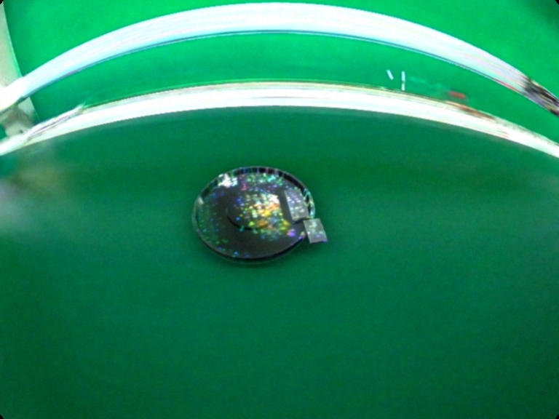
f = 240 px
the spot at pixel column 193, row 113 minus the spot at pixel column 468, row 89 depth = -3.6 cm
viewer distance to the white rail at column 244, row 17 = 11.6 cm
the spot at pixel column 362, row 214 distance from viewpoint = 9.2 cm
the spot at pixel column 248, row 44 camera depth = 17.5 cm
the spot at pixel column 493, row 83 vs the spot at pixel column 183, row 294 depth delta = 10.3 cm
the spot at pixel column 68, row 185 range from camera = 10.4 cm
